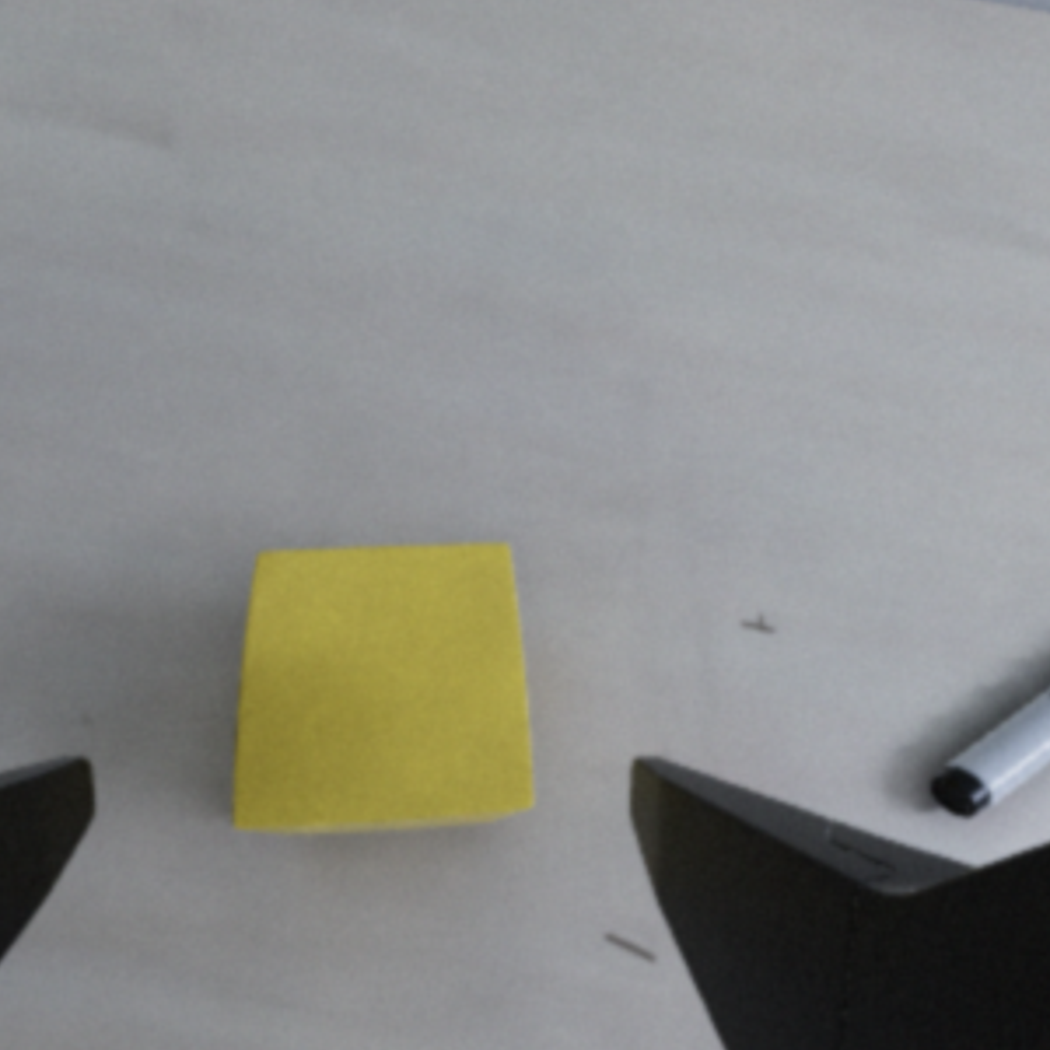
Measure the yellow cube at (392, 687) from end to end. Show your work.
True size ≈ 6.1 cm
Edge pixels: (238, 693), (524, 683)
Size in pixels = √((524 − 238)² + (693 − 683)²) = 286 px
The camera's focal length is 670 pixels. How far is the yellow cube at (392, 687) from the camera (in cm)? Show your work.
Distance = focal length × true size ÷ size in pixels = 670 × 6.1 ÷ 286 = 14.3 cm
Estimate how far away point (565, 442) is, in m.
0.240
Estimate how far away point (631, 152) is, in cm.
29.8
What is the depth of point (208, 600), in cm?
20.9
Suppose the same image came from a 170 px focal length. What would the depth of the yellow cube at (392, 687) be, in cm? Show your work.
Distance = focal length × true size ÷ size in pixels = 170 × 6.1 ÷ 286 = 3.6 cm
